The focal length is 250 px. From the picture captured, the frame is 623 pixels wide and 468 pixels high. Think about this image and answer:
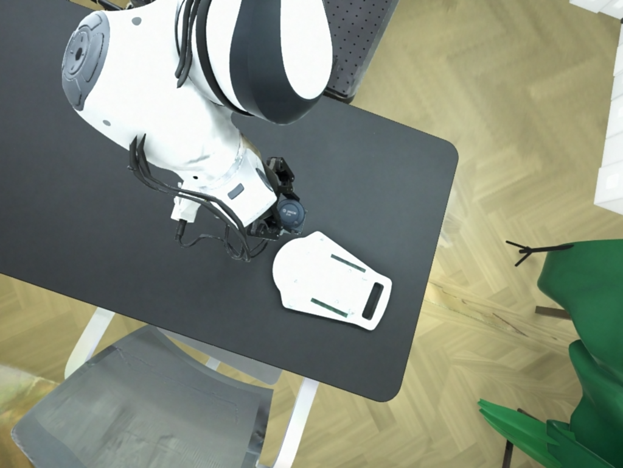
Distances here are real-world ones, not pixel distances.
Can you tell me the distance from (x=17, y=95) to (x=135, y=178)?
14.10 inches

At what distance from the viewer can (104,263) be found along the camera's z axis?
1.850 feet

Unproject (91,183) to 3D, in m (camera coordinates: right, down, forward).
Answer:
(-0.522, -0.119, 0.589)

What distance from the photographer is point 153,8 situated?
0.20 metres

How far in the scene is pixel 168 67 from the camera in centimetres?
20.3

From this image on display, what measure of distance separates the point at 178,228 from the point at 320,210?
1.133 feet

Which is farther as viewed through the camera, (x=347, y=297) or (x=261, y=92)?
(x=347, y=297)

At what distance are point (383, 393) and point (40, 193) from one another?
0.92 meters

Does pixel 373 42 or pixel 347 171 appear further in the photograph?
pixel 373 42

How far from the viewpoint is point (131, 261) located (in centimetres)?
56.9

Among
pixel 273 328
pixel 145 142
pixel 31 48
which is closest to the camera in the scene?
pixel 145 142

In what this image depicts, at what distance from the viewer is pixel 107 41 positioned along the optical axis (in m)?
0.17

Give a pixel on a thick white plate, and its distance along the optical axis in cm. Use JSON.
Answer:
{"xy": [322, 286], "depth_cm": 57.1}

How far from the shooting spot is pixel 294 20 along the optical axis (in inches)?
6.79

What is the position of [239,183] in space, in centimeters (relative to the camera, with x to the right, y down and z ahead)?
(-8.2, -5.7, 28.2)

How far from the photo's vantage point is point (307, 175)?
2.078ft

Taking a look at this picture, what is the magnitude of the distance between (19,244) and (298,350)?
670 millimetres

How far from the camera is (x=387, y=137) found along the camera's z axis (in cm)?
66.7
